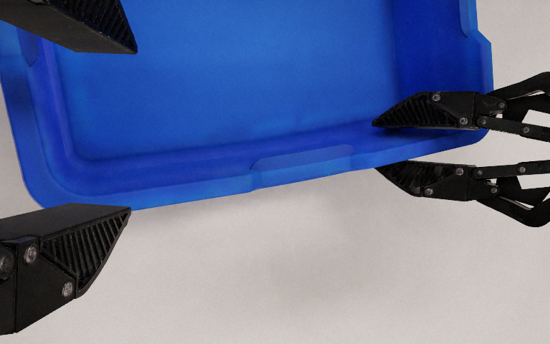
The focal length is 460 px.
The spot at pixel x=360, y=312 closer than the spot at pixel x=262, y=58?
no

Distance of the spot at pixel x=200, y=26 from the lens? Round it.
33 centimetres

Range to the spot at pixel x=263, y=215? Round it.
36 centimetres

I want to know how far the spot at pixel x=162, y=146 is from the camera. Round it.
32 centimetres

